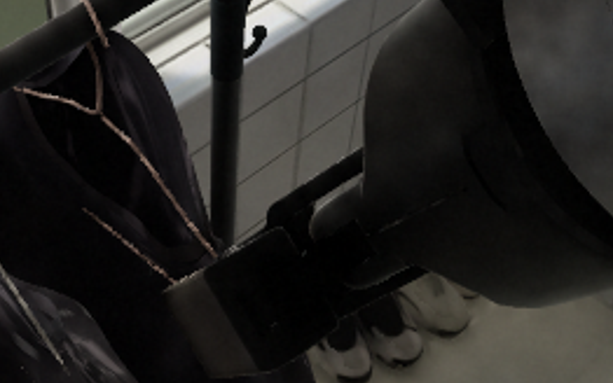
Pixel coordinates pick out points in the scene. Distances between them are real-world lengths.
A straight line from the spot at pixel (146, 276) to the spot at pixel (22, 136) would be 151 mm long.
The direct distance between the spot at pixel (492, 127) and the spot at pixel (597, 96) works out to 30 mm.
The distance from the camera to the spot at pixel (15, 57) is 583 mm.
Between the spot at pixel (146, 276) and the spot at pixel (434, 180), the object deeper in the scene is the spot at pixel (146, 276).
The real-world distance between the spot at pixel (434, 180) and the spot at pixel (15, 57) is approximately 437 mm.
